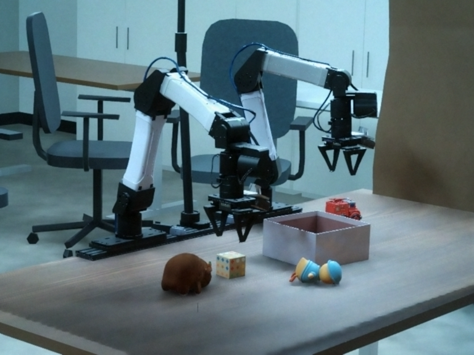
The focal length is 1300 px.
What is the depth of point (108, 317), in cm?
267.5
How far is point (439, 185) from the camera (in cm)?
384.1
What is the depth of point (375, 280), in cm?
301.5
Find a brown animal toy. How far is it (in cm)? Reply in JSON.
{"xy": [199, 271], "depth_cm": 286.5}
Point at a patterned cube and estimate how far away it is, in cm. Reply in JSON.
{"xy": [232, 269], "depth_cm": 298.9}
